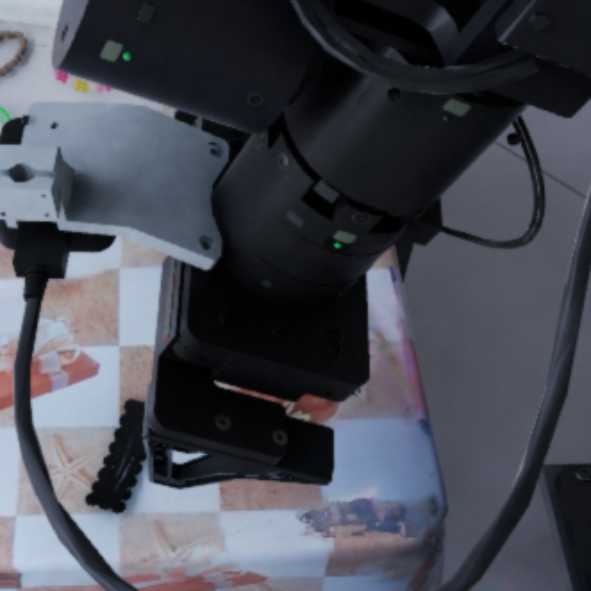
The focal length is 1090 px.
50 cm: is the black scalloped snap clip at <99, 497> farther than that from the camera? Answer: yes
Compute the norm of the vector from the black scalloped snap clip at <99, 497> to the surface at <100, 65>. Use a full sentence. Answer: The distance from the black scalloped snap clip at <99, 497> to the surface at <100, 65> is 46.8 cm.
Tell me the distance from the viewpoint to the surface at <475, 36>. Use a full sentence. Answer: The distance from the camera to the surface at <475, 36> is 25.4 cm.
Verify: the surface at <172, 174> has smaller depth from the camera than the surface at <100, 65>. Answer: no
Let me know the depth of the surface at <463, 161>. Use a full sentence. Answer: From the lens, the surface at <463, 161> is about 31.1 cm away.
